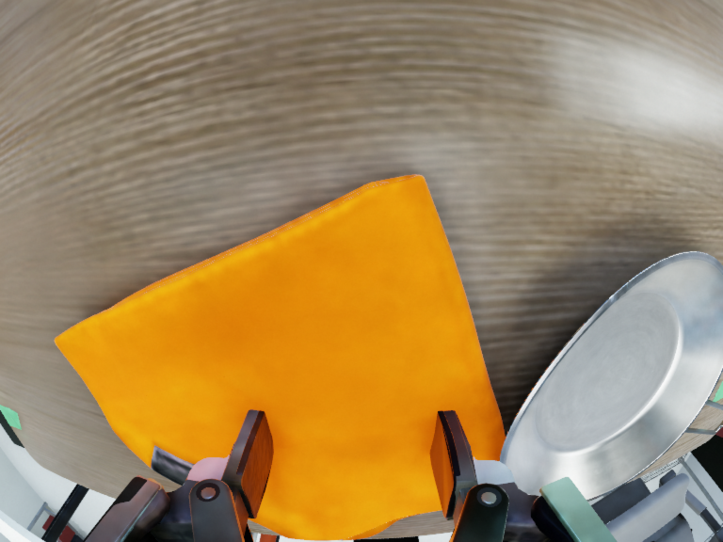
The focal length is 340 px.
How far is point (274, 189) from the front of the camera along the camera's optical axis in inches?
3.81

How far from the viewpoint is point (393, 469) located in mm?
116

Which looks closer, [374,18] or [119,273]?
[374,18]

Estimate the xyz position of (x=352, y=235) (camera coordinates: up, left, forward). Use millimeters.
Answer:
(9, 2, 83)

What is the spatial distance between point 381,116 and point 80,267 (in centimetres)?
13.1

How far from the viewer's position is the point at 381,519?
0.124 m

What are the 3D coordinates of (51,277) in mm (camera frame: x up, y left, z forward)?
(-3, 142, 107)

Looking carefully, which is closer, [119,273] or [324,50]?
[324,50]

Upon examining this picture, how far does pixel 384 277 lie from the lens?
8.7 centimetres

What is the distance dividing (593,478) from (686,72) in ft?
0.658

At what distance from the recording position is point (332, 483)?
11.6cm

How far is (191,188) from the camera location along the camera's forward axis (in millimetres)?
96

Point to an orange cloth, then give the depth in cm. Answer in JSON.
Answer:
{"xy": [349, 341], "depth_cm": 9.4}

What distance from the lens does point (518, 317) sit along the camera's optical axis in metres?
0.110

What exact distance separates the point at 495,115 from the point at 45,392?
0.885ft

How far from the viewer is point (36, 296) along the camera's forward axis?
0.111 m

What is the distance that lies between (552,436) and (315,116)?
167mm
